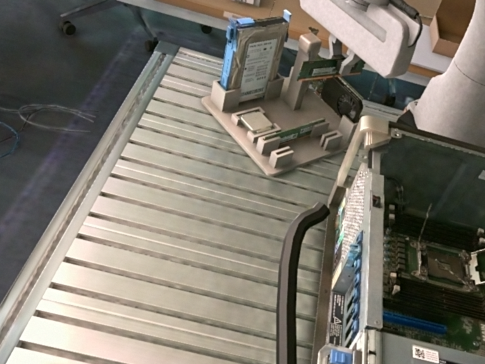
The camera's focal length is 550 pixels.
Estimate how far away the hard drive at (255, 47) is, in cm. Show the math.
Actual size ≈ 14.7 cm
Opposite edges: (248, 100), (259, 19)
Apparent size = √((259 - 248)² + (100 - 19)²) = 82 px
Distance from the camera = focal length × actual size / apparent size = 550 × 14.7 / 82 = 98.6 cm
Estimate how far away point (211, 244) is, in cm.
77.5
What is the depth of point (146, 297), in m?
0.680
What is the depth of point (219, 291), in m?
0.713
